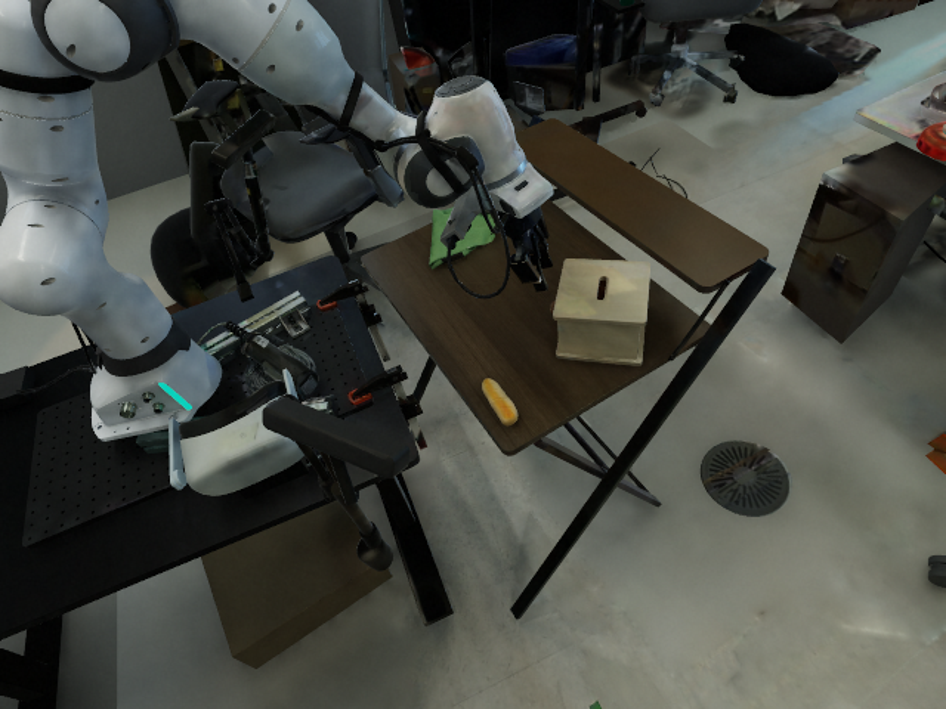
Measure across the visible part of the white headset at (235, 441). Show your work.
True size ≈ 12.1 cm
Opposite edges: (222, 410), (254, 482)
Size in pixels = √((254 − 222)² + (482 − 410)²) = 79 px
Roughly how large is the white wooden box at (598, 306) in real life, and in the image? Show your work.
True size ≈ 18.2 cm
Opposite edges: (594, 361), (602, 260)
Size in pixels = √((602 − 594)² + (361 − 260)²) = 101 px
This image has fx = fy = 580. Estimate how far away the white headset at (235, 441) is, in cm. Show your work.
Distance from the camera = focal length × true size / size in pixels = 580 × 12.1 / 79 = 88.8 cm
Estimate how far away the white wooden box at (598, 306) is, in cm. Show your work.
Distance from the camera = focal length × true size / size in pixels = 580 × 18.2 / 101 = 104.5 cm
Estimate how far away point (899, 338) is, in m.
1.793
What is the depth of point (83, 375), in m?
1.182
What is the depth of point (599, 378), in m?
1.008
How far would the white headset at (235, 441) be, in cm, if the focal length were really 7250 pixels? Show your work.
Distance from the camera = focal length × true size / size in pixels = 7250 × 12.1 / 79 = 1110.4 cm
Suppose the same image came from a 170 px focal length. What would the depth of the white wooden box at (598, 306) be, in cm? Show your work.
Distance from the camera = focal length × true size / size in pixels = 170 × 18.2 / 101 = 30.6 cm
